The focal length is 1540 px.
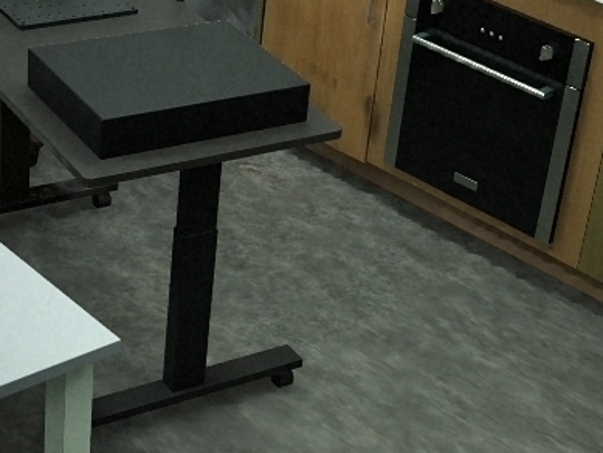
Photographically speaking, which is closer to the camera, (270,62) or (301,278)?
(270,62)

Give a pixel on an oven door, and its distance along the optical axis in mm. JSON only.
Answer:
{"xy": [503, 149], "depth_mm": 4145}

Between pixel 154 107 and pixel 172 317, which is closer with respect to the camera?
pixel 154 107

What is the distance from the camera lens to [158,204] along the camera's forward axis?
174.42 inches

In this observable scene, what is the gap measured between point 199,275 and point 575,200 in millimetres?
1169

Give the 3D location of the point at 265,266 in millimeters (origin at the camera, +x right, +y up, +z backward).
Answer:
(-97, -107, -4195)

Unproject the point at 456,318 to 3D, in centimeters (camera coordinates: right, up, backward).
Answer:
(40.8, -24.3, -406.1)

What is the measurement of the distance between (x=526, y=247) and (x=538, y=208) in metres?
0.239

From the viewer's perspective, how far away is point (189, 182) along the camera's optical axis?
326.5 cm

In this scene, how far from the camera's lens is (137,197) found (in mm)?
4449

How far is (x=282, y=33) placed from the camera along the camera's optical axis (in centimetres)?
462.3

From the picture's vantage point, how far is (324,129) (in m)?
3.246

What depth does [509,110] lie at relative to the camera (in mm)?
4090

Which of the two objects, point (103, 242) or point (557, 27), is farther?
point (103, 242)

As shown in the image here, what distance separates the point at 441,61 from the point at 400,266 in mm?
573

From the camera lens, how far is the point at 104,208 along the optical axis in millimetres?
4376

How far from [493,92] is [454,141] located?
213 mm

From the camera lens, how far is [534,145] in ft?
13.345
